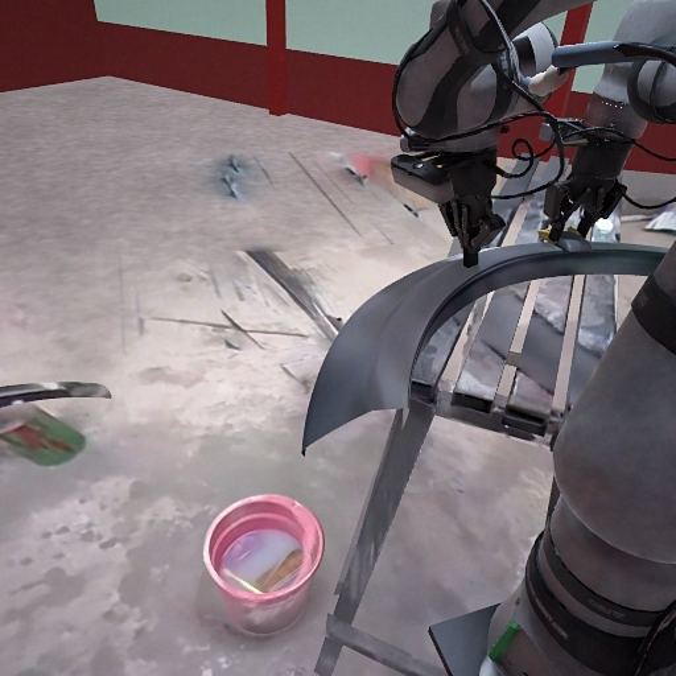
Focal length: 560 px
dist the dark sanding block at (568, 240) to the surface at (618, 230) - 0.324 meters
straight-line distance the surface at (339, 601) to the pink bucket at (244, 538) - 0.441 meters
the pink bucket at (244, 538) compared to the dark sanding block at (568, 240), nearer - the dark sanding block
